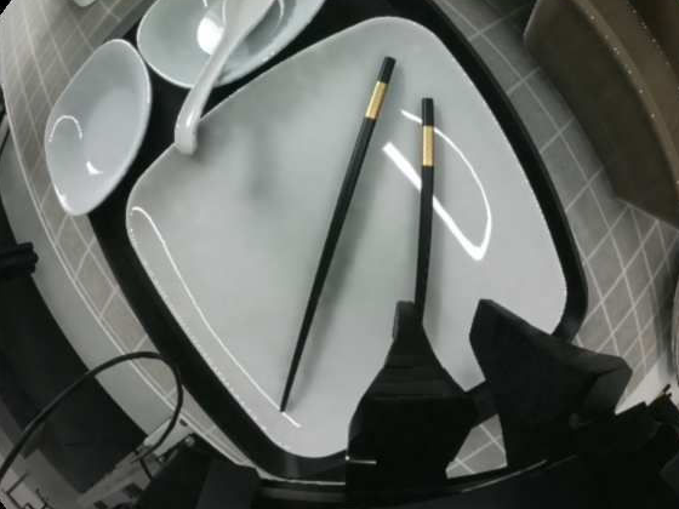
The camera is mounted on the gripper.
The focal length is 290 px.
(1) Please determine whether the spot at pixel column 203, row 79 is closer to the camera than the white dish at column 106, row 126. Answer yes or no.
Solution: Yes.
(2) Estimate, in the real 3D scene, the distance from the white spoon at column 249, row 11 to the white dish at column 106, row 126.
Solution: 0.143 m
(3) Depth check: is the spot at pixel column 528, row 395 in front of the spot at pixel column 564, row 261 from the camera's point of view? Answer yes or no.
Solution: Yes.
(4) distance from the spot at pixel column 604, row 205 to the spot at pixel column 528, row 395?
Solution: approx 0.203 m
